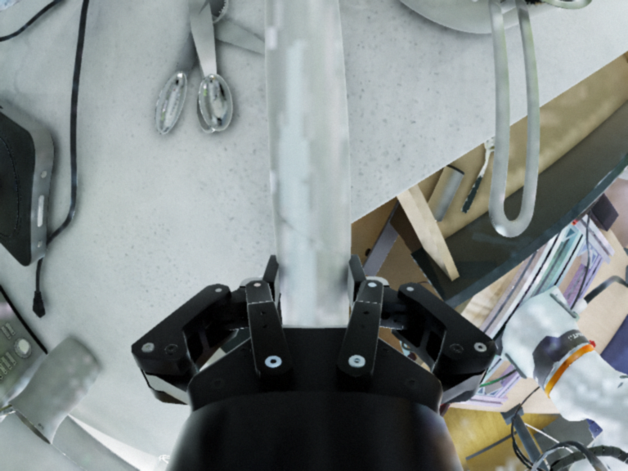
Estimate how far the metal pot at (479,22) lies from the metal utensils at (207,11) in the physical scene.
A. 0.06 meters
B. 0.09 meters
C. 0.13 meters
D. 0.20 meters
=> D
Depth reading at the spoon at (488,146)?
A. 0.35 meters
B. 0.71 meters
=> A
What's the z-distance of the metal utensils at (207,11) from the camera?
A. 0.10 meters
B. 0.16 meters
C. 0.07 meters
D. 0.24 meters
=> B
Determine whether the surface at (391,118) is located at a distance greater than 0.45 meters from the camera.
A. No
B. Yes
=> A
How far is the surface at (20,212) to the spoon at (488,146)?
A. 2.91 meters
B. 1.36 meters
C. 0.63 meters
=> C
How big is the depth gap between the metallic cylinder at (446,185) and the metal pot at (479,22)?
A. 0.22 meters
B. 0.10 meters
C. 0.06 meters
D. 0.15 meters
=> A
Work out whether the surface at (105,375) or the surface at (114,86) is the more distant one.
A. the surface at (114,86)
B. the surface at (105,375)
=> B
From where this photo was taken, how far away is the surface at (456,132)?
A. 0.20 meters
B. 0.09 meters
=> A
